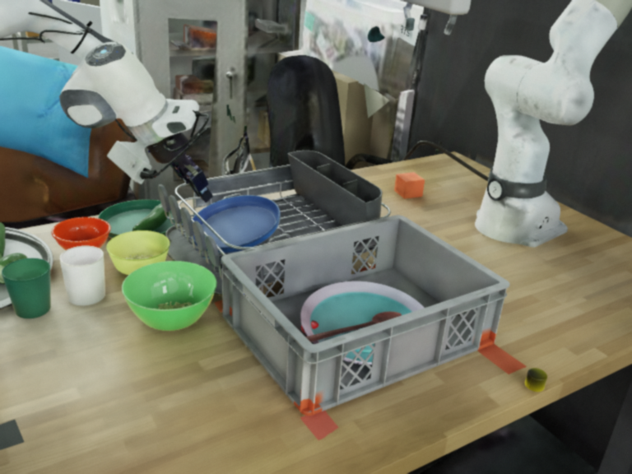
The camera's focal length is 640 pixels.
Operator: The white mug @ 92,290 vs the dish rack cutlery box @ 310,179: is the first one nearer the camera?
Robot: yes
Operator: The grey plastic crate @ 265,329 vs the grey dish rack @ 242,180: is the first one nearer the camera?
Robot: yes
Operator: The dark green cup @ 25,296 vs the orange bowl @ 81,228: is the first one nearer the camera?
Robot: yes
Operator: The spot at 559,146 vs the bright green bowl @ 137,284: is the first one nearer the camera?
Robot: no
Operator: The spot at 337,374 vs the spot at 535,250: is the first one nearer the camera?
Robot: yes
